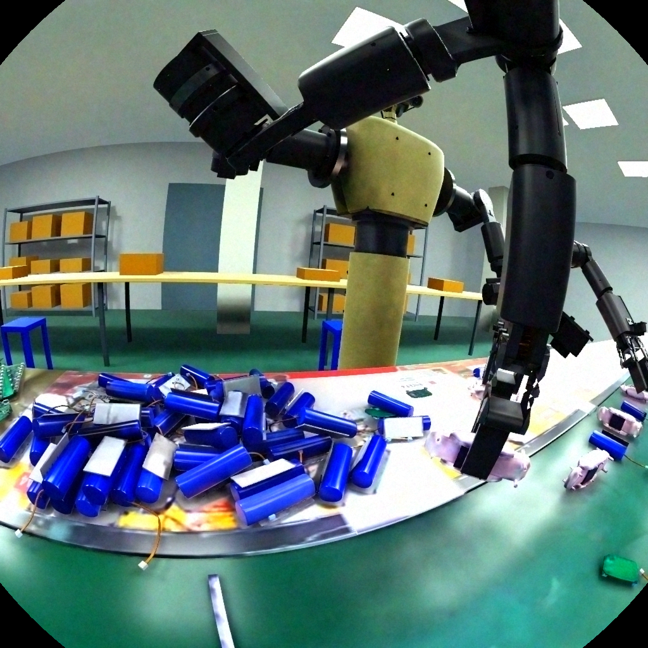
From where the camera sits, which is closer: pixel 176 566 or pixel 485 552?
pixel 176 566

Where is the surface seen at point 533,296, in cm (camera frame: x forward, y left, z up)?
(12.8, -11.6, 1.5)

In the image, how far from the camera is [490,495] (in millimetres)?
205

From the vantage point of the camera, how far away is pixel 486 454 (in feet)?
0.553

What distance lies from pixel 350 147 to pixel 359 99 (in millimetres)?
433

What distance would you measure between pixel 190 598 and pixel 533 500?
0.970ft

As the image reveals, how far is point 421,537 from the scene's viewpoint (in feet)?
0.550

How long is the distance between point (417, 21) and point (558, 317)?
22.5 cm

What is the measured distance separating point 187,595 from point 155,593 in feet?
0.070

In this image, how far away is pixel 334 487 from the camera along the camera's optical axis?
200 mm

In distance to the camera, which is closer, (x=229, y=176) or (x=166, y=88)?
(x=166, y=88)

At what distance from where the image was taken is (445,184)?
0.697 m

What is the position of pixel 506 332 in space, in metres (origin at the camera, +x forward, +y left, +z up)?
(0.168, -0.125, -0.006)

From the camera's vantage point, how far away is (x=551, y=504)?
175 millimetres

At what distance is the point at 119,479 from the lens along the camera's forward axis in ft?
0.517

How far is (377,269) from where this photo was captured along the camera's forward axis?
0.646 meters
